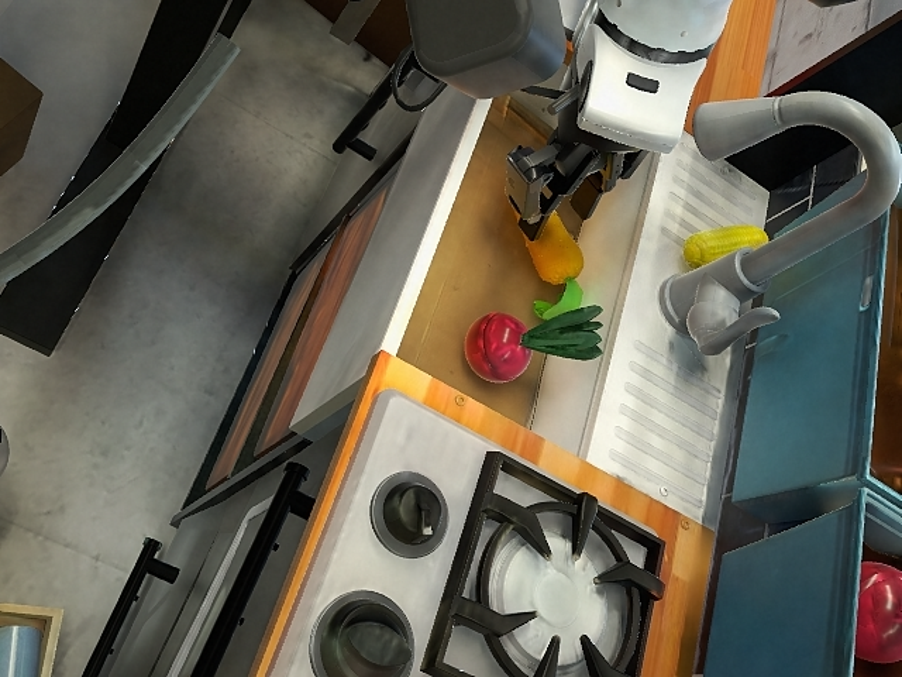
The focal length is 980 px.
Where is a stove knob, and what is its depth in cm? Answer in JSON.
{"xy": [372, 650], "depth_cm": 50.5}
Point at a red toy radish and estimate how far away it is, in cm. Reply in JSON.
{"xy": [503, 339], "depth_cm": 71.3}
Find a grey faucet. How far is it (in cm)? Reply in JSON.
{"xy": [854, 122], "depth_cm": 57.0}
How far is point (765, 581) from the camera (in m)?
0.58
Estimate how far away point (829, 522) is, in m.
0.55
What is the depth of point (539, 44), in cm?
23.0
